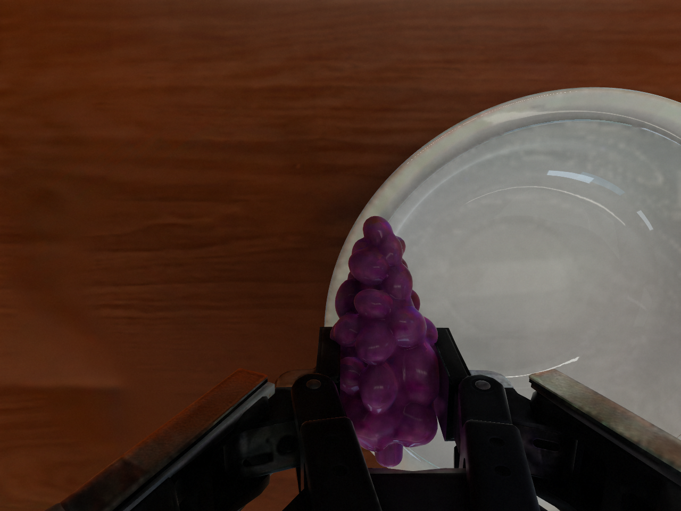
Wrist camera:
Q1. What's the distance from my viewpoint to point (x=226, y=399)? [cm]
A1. 12.0 cm.

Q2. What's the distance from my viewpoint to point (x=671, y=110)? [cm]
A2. 19.3 cm.

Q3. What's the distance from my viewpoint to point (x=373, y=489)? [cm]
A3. 9.3 cm.

